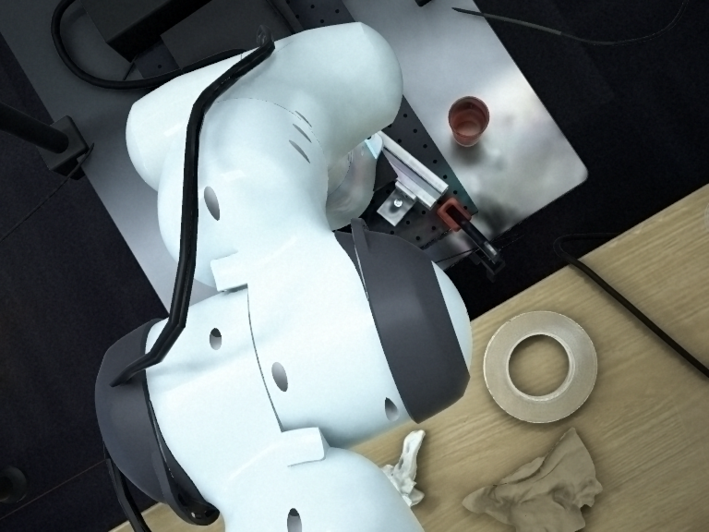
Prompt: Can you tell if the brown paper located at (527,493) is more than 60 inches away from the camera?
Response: no

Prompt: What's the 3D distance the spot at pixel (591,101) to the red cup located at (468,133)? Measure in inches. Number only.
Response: 32.4

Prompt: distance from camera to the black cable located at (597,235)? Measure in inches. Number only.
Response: 41.3

